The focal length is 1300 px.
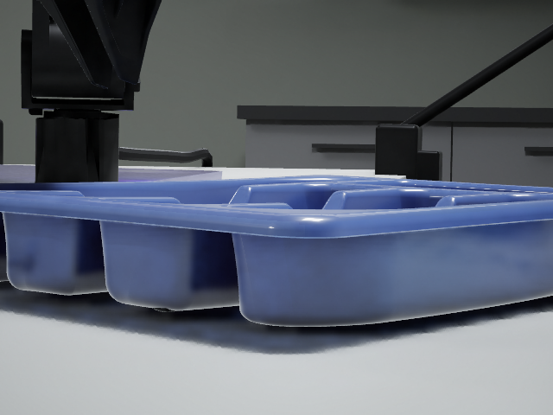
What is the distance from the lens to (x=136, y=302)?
21.18 inches

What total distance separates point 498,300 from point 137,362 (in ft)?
0.67

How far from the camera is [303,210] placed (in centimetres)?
48.5

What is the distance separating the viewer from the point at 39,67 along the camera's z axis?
0.93 m

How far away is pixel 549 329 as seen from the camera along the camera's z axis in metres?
0.52

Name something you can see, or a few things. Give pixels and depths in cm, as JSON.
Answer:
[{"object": "blue cutlery tray", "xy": [89, 245], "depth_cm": 57.2}]

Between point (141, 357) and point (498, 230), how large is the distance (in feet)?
0.64

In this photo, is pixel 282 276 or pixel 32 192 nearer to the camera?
pixel 282 276

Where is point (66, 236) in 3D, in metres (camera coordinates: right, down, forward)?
(-0.091, 0.013, 0.566)

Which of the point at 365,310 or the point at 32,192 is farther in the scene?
the point at 32,192

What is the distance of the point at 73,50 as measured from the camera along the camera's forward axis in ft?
2.27

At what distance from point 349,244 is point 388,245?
0.056ft

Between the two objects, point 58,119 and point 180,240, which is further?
point 58,119

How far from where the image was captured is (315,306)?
1.643 ft

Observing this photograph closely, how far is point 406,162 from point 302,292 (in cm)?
102.6

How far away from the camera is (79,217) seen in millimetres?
529

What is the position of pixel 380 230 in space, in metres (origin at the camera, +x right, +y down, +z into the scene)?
(0.038, 0.008, 0.479)

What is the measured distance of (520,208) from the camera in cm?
55.7
